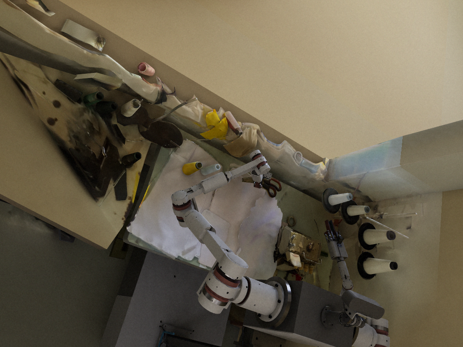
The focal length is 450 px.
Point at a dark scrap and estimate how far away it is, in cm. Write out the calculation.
Location: (115, 171)
Edge pixels: (116, 162), (125, 200)
Span in the image = √((125 - 116)² + (200 - 162)²) = 39 px
True span ≈ 15.8 cm
Distance = focal length · true span / span in the image = 450 · 15.8 / 39 = 182.3 cm
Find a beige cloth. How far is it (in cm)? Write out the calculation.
Location: (242, 146)
Edge pixels: (230, 153), (256, 133)
Span in the image = √((256 - 230)² + (153 - 133)²) = 33 px
True span ≈ 15.9 cm
Distance = focal length · true span / span in the image = 450 · 15.9 / 33 = 216.8 cm
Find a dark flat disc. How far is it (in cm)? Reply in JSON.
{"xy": [169, 136], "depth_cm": 196.8}
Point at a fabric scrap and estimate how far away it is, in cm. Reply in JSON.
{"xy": [72, 31], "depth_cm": 171.2}
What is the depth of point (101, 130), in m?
1.835
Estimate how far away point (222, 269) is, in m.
1.371
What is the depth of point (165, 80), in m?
1.953
